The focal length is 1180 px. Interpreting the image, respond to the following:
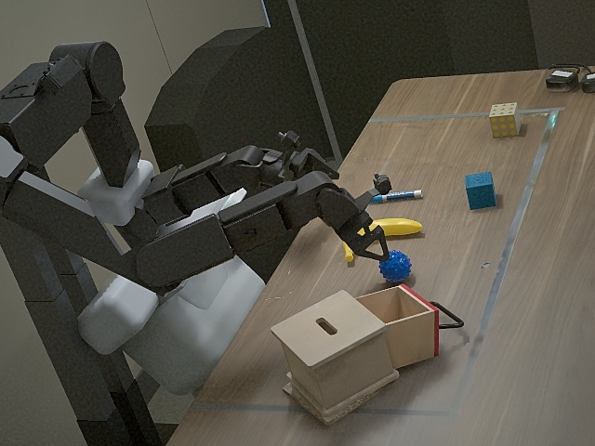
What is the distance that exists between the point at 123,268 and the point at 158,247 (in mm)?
75

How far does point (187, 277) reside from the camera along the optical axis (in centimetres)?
205.3

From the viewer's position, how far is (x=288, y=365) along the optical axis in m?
2.051

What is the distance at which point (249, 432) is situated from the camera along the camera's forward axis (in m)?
1.988

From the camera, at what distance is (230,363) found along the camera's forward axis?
2171 millimetres

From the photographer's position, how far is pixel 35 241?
2371 mm

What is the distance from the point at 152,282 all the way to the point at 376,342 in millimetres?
402

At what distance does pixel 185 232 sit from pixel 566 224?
75.2 centimetres

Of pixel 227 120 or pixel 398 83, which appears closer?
pixel 398 83

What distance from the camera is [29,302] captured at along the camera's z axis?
2.443m

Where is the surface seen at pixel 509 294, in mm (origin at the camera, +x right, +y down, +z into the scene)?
(383, 129, 2135)

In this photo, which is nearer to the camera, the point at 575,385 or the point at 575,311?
the point at 575,385

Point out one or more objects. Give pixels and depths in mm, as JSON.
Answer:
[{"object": "patterned cube", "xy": [506, 122], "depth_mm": 2616}, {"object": "light wooden box", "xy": [352, 354], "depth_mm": 1937}, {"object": "open wooden drawer", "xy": [403, 321], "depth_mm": 1973}, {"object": "wooden board", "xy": [335, 417], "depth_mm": 1951}, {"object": "blue spiky ball", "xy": [394, 270], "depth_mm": 2226}]

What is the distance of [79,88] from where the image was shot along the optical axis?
7.549 feet

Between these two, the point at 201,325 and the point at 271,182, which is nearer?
the point at 271,182

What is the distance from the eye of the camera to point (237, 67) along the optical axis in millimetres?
3861

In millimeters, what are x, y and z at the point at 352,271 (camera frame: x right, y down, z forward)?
(109, 96, 2330)

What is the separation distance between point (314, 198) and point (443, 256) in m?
0.339
